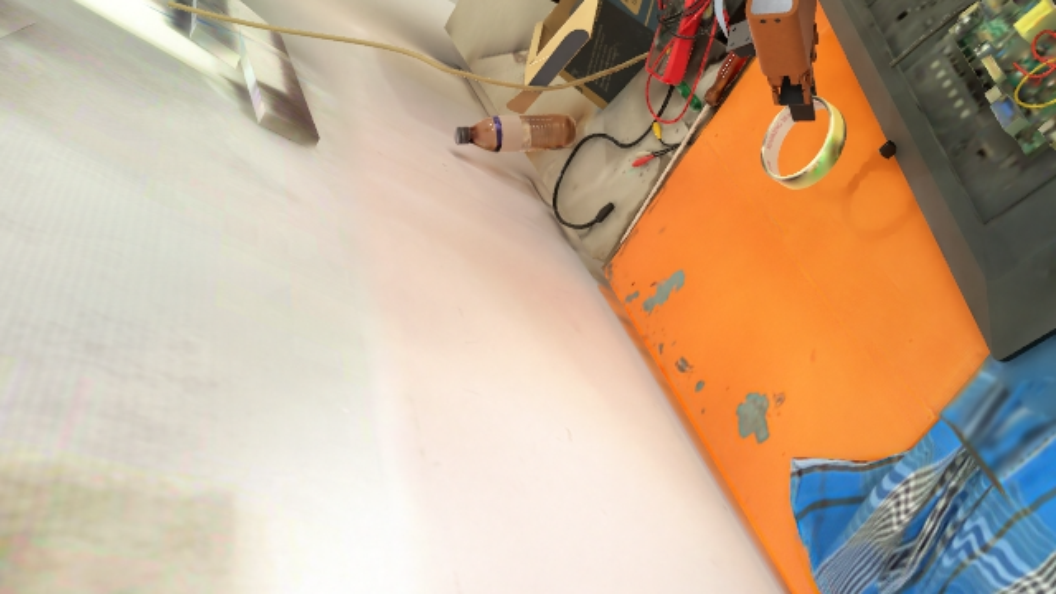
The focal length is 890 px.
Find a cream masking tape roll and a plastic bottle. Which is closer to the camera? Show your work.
Cream masking tape roll: at (829, 155), depth ≈ 82.3 cm
Plastic bottle: at (528, 127), depth ≈ 143.4 cm
Comparison: 82.3 < 143.4
Closer: cream masking tape roll
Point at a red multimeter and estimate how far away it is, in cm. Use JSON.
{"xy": [669, 32], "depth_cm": 120.7}
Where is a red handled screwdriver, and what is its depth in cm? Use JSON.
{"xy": [715, 94], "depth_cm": 116.3}
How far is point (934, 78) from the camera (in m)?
0.829
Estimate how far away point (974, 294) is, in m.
0.720
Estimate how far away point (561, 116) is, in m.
1.461
